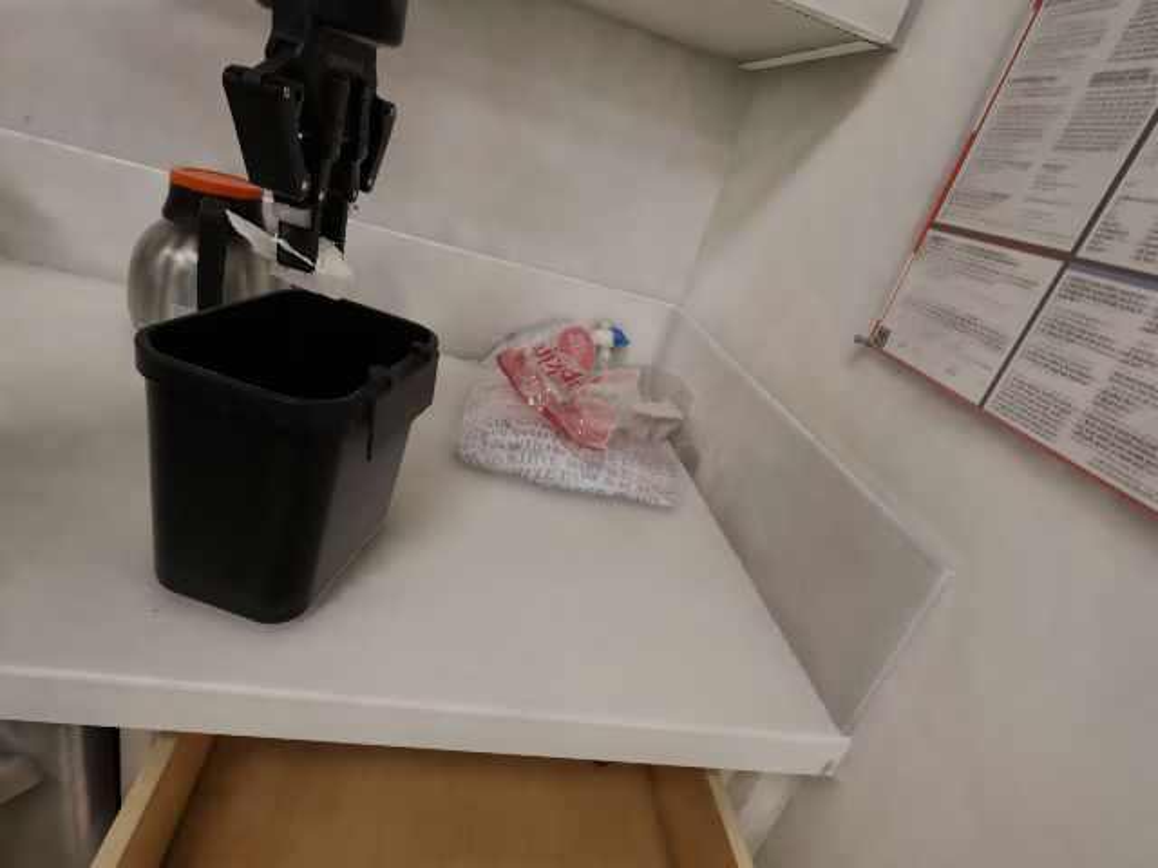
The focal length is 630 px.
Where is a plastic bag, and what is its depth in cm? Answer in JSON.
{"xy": [607, 411], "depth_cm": 66.4}
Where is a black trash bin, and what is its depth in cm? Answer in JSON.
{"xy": [257, 413], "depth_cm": 32.4}
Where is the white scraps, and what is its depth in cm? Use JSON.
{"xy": [341, 279], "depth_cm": 38.3}
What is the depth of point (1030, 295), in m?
0.38
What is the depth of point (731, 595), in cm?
57.5
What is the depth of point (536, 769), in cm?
54.9
